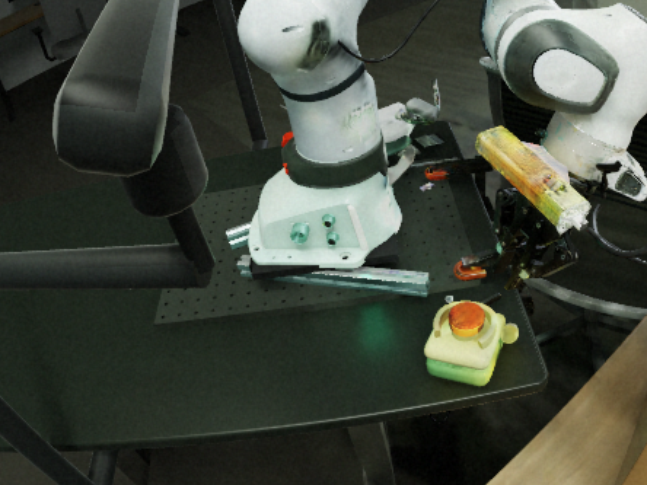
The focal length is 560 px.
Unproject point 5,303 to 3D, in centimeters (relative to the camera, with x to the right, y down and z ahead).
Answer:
(-57.1, 11.0, 88.8)

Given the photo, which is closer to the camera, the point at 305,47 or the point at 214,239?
the point at 305,47

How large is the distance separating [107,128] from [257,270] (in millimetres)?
621

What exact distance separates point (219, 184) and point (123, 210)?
19.7cm

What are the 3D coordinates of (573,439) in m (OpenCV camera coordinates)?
(0.354, 0.288, 0.715)

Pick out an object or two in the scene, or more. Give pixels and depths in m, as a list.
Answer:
- stop button (472, 361): 0.575 m

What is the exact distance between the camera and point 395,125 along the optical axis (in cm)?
86.2

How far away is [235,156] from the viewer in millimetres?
1095

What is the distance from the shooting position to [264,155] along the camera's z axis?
1.079 metres

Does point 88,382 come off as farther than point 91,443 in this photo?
Yes

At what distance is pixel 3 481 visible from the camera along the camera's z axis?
164.6 cm

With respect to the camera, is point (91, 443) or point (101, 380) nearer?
point (91, 443)

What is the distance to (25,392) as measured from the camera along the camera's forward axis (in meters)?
0.727

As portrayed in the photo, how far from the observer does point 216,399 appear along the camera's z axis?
0.669 m

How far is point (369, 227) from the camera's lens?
724mm

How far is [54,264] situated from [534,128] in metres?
0.938

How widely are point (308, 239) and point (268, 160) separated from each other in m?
0.359

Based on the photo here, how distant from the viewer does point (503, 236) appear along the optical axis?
0.659 meters
